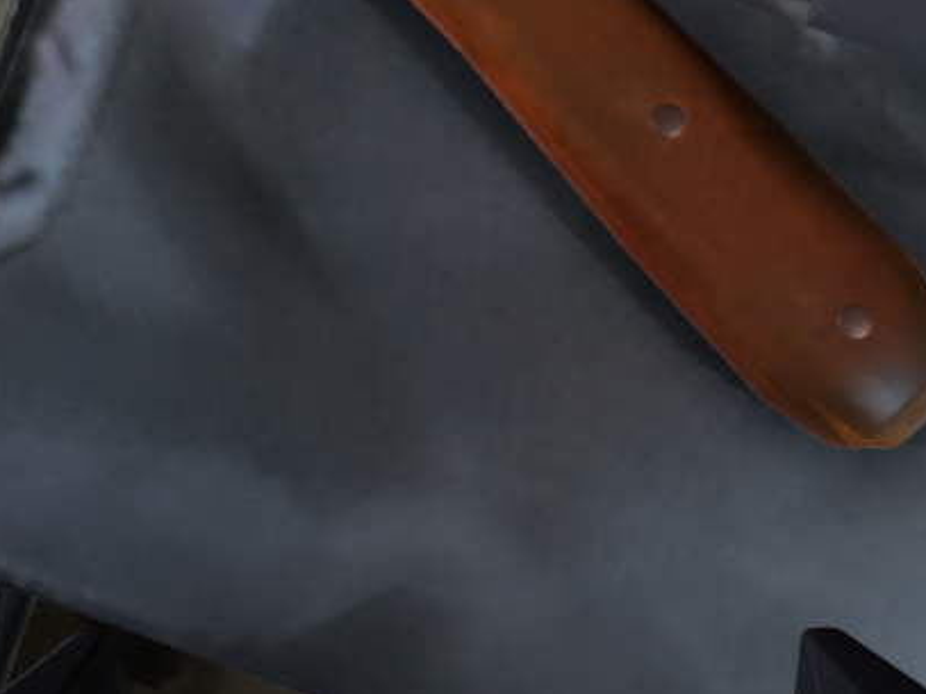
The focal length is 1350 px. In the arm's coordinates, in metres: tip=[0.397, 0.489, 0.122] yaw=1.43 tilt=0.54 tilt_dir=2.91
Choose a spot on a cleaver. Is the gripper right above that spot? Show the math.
Cleaver: at (695, 137)
Spot straight below the gripper: (406, 558)
Error right in the picture ≈ 0.043 m
Error up in the picture ≈ 0.064 m
Picture right, in the arm's axes = (cos(yaw), sin(yaw)) = (cos(1.43), sin(1.43)) = (0.140, 0.990)
Picture up, in the arm's axes = (-sin(yaw), cos(yaw)) = (-0.990, 0.140)
Move = error right × picture right + error up × picture up = 0.043 × (0.140, 0.990) + 0.064 × (-0.990, 0.140) = (-0.057, 0.052) m
Target = tip + move = (0.397, 0.489) + (-0.057, 0.052) = (0.340, 0.541) m
Length of the move = √((-0.057)² + 0.052²) = 0.077 m
Lined up (within 0.02 m)? 0.077 ≥ 0.02, so no
